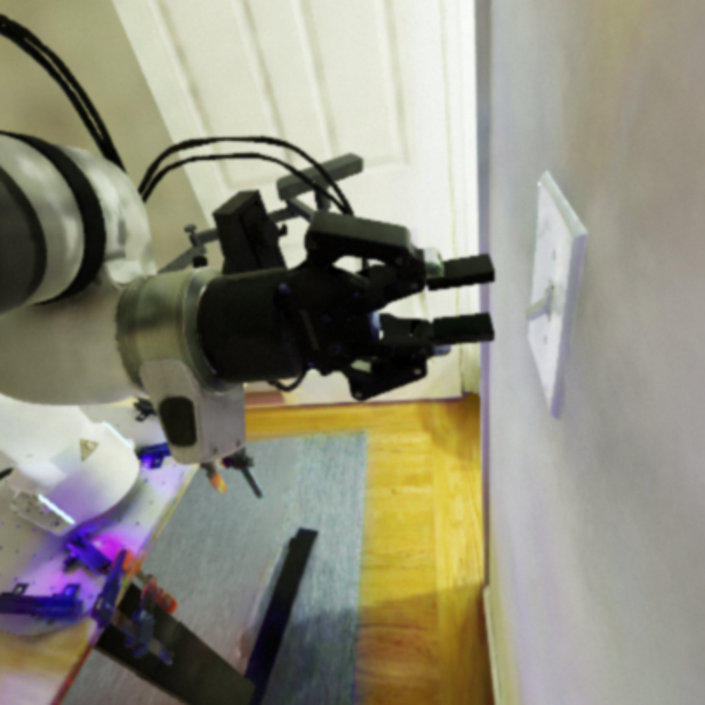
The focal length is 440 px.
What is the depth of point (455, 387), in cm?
189.1
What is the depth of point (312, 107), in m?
1.233
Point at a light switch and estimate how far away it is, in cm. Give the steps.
Location: (552, 335)
Edges: (549, 410), (564, 198)
Size in pixels = sqrt((564 - 549)^2 + (410 - 198)^2) = 213 px
Actual size ≈ 12.6 cm
Depth = focal length * actual size / size in pixels = 440 * 12.6 / 213 = 26.0 cm
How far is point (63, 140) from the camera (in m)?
1.497
